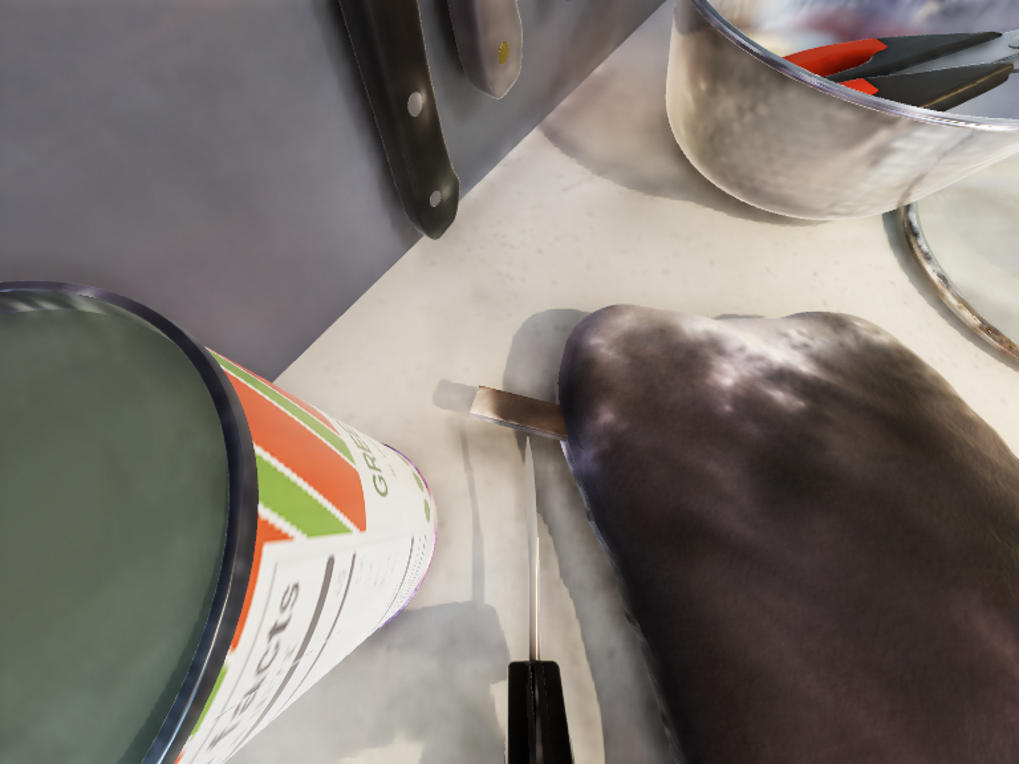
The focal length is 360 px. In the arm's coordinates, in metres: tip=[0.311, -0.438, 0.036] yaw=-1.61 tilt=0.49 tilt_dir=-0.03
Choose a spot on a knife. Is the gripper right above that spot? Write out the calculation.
Knife: at (392, 21)
Going straight down, the gripper lands at: (529, 662)
Gap right in the picture ≈ -0.040 m
Gap up in the picture ≈ 0.173 m
Picture right, in the arm's axes = (cos(yaw), sin(yaw)) = (cos(-1.61), sin(-1.61)) = (-0.039, -0.999)
Picture up, in the arm's axes = (-sin(yaw), cos(yaw)) = (0.999, -0.039)
Move = gap right × picture right + gap up × picture up = -0.040 × (-0.039, -0.999) + 0.173 × (0.999, -0.039) = (0.174, 0.033) m
New position = tip + move = (0.311, -0.438) + (0.174, 0.033) = (0.485, -0.405) m
Distance to move = √(0.174² + 0.033²) = 0.177 m
Lined up (within 0.02 m)? 0.177 ≥ 0.02, so no
